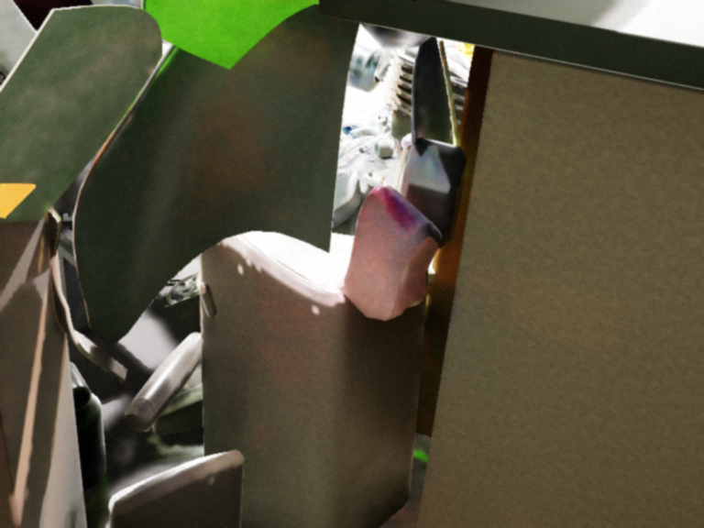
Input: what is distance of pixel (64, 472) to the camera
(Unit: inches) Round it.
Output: approximately 28 in
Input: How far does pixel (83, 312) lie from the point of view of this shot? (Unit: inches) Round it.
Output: approximately 42 in
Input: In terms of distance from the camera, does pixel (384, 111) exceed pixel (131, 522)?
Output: yes
